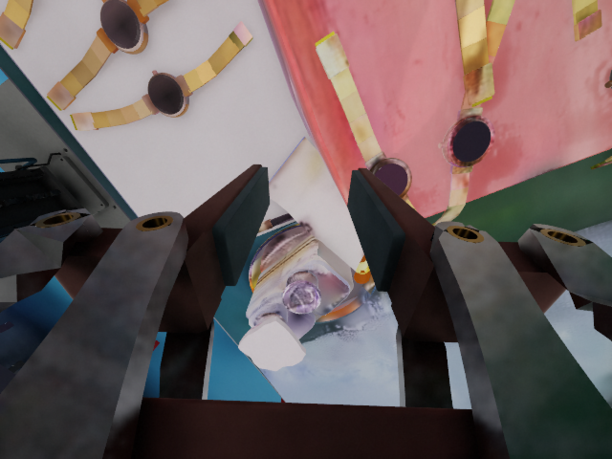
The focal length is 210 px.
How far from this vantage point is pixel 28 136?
59.0cm

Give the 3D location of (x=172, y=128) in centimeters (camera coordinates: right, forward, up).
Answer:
(-14.8, 23.4, 11.2)

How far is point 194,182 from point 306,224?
14.6 cm

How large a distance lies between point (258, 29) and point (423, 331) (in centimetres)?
27.2

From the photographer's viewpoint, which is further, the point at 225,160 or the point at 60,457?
the point at 225,160

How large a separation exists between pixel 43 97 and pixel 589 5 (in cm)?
47.6

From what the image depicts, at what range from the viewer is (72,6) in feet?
0.637

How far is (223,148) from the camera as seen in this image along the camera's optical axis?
24.2 centimetres

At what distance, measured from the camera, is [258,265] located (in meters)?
0.298

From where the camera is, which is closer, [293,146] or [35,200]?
[293,146]

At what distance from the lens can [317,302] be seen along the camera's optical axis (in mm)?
206

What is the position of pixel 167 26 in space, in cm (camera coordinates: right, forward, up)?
(-13.1, 19.9, 19.3)

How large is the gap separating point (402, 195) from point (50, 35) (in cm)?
36.7

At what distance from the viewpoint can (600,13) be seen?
14.2 cm

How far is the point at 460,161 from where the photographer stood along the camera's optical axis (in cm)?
17.3

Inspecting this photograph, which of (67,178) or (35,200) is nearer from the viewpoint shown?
(35,200)

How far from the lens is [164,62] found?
0.690ft
